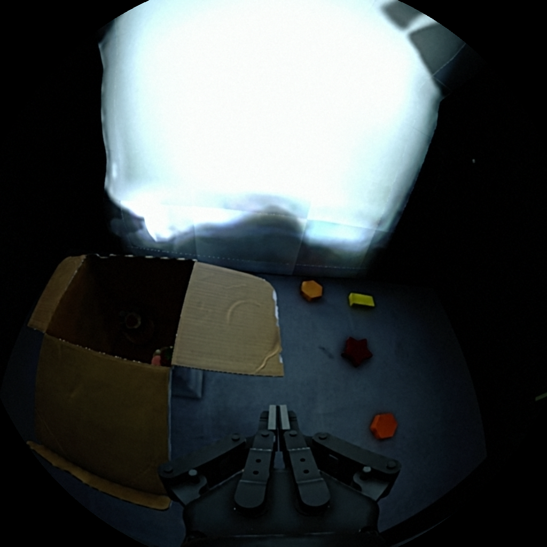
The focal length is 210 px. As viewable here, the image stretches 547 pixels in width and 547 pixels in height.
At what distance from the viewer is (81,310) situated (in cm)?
20.4

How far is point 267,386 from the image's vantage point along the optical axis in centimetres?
30.7

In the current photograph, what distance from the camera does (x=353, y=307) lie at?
0.452 meters

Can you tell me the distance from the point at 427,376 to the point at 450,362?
11.6cm

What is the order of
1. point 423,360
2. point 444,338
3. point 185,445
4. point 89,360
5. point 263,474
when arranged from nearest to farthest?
point 263,474
point 89,360
point 185,445
point 423,360
point 444,338

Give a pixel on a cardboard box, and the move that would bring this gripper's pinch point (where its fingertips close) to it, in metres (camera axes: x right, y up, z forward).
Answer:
(86, 387), offset (-0.181, 0.009, -0.022)

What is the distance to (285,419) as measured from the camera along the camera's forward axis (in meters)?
0.123

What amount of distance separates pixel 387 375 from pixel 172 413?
1.319 ft

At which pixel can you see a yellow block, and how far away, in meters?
(354, 299), 0.449 meters

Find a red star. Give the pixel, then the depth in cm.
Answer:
(358, 352), 35.7 cm

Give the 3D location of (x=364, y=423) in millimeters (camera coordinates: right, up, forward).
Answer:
(160, -263, 273)

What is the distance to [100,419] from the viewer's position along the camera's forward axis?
0.348 ft

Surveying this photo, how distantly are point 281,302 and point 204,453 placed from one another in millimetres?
359

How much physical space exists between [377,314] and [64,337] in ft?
1.962

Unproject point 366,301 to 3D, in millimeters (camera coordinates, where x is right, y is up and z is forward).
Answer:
(220, -66, 452)

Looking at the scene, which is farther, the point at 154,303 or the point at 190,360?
the point at 154,303

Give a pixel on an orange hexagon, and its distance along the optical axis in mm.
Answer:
[387,425], 256 mm

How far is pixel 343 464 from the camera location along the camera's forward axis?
0.248ft

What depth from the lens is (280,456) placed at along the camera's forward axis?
0.226 m

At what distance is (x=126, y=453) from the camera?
98 millimetres

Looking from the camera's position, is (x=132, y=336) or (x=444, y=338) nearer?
(x=132, y=336)
